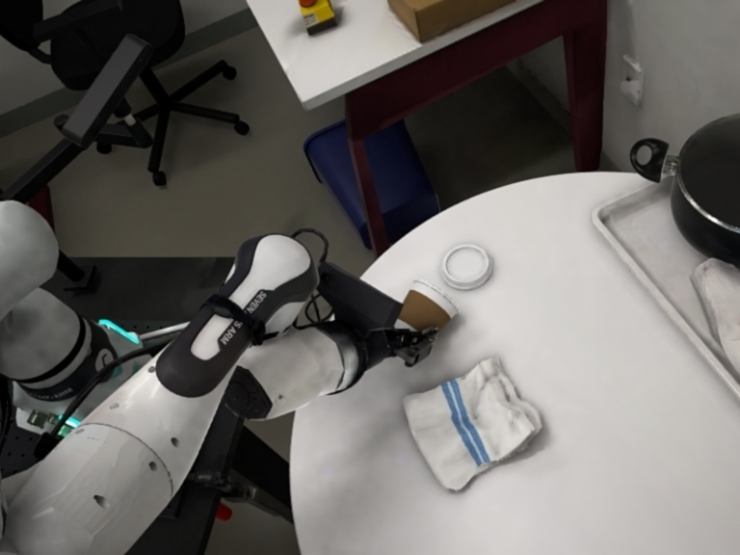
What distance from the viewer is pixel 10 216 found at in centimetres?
69.6

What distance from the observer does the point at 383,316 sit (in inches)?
31.95

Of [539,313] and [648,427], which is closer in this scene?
[648,427]

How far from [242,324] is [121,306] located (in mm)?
584

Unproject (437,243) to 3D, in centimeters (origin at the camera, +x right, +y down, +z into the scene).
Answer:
(11.9, -6.0, 112.1)

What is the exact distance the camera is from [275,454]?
1.27 metres

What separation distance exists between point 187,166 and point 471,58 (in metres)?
1.40

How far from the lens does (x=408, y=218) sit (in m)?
2.02

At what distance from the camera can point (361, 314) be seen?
0.83 m

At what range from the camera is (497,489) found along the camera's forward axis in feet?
2.86

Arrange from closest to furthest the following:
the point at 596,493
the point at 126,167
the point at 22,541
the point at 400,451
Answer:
the point at 22,541 < the point at 596,493 < the point at 400,451 < the point at 126,167

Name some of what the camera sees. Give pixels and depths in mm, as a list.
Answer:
- black pot (687, 222): 939 mm

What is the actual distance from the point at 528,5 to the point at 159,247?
1513 mm

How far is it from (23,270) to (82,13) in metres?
1.54

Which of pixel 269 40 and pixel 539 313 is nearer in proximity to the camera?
pixel 539 313

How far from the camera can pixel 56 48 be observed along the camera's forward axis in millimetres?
2291

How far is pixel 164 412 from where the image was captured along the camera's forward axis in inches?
23.82

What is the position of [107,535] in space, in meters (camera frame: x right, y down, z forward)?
(-0.210, 0.207, 0.533)
